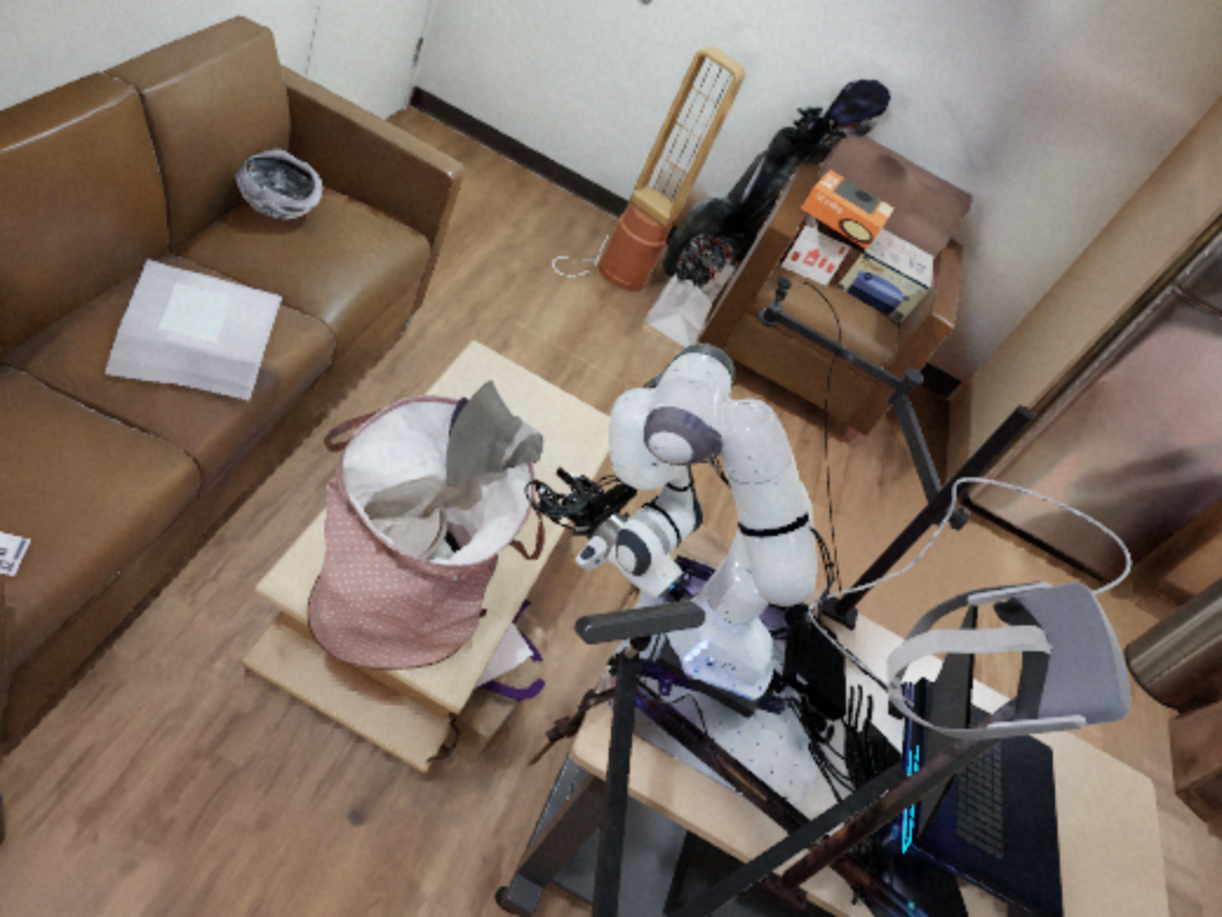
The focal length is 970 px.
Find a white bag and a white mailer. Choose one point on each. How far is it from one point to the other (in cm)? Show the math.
White bag: at (682, 269), depth: about 380.1 cm
White mailer: at (205, 353), depth: about 237.1 cm
Gap in the image plane: about 140.0 cm
Depth gap = 380.1 - 237.1 = 143.0 cm
Distance = sqrt(gap in the image plane^2 + depth gap^2) = sqrt(140.0^2 + 143.0^2) = 200.1 cm
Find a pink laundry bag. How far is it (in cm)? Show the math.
Pixel: (384, 631)
Edges: (416, 667), (444, 397)
Size in the image = sqrt((444 - 416)^2 + (667 - 397)^2) = 271 px
Physical size: about 57.5 cm
Distance = focal length * physical size / size in the image = 970 * 57.5 / 271 = 205.8 cm
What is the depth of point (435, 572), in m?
1.750
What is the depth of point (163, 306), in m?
2.466
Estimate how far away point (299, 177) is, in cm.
291.0
